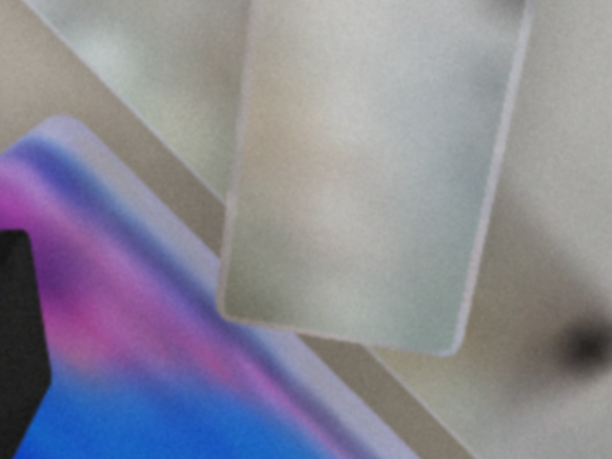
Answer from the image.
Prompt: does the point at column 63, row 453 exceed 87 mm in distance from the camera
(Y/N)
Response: Y

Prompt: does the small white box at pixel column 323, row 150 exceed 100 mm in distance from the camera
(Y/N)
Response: Y

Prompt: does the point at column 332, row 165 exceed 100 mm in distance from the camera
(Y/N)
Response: Y

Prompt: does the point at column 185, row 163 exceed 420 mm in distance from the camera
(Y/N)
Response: N

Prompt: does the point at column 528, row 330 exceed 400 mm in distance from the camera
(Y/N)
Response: N

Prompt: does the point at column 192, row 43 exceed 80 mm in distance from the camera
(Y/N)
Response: Y

